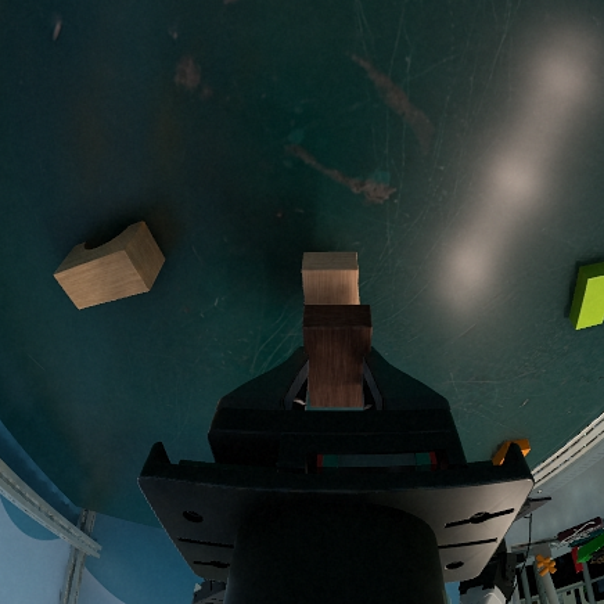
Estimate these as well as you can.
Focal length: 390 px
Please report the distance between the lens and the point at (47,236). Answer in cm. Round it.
Approx. 21 cm
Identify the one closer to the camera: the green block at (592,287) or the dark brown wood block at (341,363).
The dark brown wood block
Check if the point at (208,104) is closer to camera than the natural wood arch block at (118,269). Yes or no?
Yes
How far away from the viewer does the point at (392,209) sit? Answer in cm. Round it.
Approx. 19 cm
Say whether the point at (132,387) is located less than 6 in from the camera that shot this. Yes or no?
No
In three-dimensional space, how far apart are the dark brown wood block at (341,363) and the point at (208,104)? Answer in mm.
Approx. 133 mm
